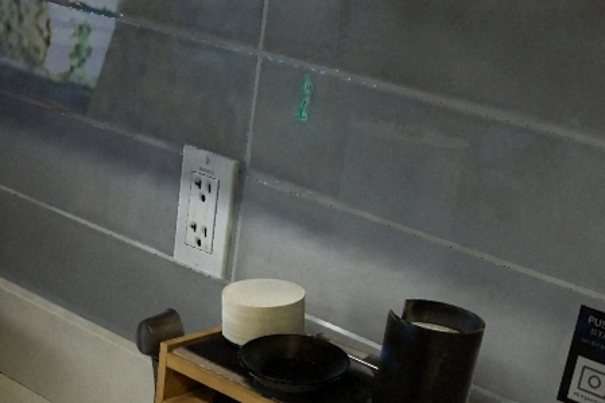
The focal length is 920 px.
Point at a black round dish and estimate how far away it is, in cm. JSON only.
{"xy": [313, 355], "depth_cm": 69.8}
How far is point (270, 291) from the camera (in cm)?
72.9
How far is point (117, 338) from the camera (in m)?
0.935
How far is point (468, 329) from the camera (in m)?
0.658
